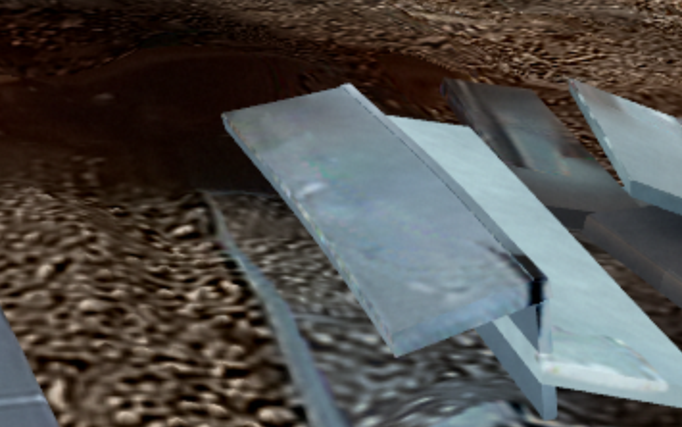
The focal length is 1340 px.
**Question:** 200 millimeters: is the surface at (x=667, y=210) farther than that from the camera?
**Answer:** Yes.

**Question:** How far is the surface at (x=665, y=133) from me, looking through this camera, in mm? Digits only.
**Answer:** 317

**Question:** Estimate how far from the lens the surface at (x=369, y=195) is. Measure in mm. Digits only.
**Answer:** 250

